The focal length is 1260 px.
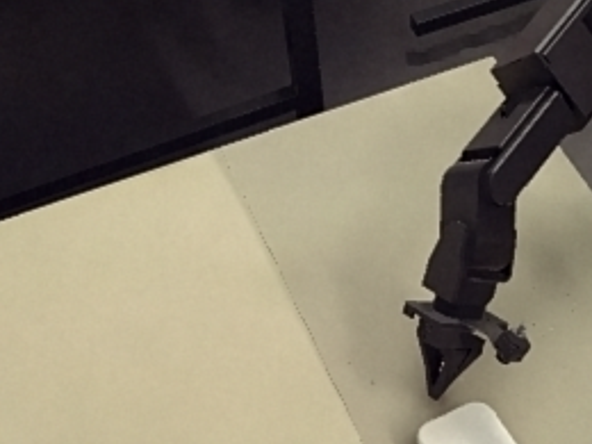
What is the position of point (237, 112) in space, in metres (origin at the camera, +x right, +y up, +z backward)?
(-0.125, 0.232, -2.725)

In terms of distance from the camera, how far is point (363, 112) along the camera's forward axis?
1702 millimetres

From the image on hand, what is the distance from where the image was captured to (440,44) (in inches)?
116.51

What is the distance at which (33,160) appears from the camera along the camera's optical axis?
283.9 centimetres

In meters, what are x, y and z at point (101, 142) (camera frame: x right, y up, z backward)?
(-0.439, 0.178, -2.856)

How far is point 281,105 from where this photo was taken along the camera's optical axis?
2.745 m

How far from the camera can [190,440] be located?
4.530 feet

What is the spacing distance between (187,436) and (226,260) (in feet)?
0.837

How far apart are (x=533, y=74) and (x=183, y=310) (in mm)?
490

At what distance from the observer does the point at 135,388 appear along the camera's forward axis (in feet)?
4.712

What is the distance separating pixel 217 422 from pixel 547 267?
0.433 meters

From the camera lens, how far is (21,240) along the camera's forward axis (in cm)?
161.0

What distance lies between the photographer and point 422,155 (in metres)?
1.637

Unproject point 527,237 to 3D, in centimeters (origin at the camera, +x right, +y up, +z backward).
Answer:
(27.9, -2.0, -152.8)

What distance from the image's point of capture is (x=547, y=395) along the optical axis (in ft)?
4.509
